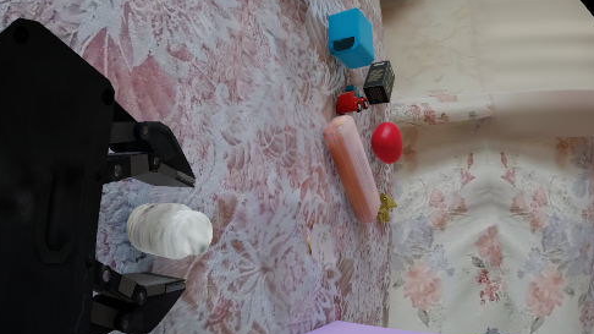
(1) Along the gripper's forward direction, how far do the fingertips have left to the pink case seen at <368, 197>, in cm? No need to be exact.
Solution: 25
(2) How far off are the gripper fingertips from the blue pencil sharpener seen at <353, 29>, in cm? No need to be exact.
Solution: 36
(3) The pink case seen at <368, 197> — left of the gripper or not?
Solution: nope
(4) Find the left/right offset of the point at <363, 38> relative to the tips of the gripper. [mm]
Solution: 139 right
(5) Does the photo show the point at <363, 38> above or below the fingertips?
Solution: above
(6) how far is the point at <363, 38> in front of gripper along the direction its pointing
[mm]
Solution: 191
